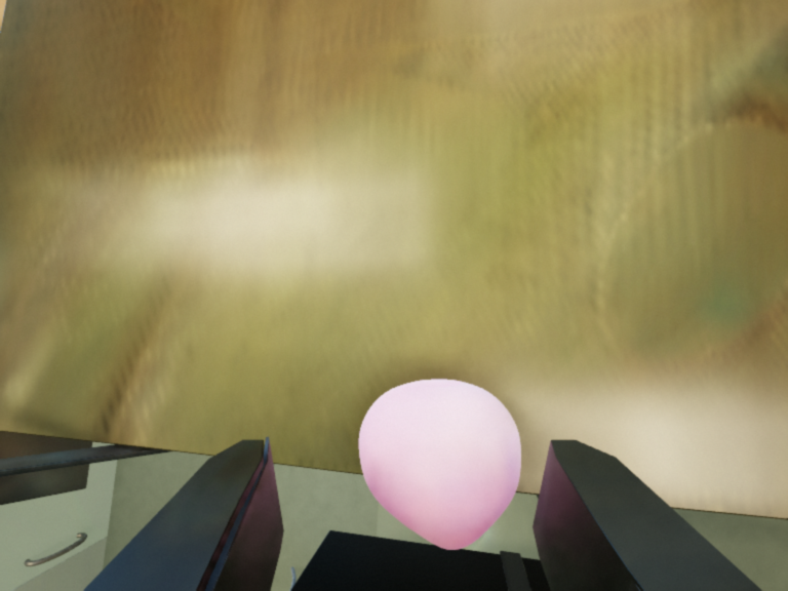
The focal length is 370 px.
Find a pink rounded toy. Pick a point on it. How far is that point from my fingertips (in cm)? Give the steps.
Where the fingertips would meet: at (411, 484), depth ≈ 7.6 cm
Pink rounded toy: at (464, 432), depth ≈ 8.2 cm
Forward = object depth − fingertip depth = 8.2 − 7.6 = 0.6 cm
Right of the fingertips ≈ 1.2 cm
Down from the fingertips ≈ -0.9 cm
Total distance = √(forward² + right² + down²) = √(0.6² + 1.2² + (-0.9)²) = 1.6 cm
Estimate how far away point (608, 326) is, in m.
0.116
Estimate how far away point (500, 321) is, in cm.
12.1
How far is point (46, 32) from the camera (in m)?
0.167
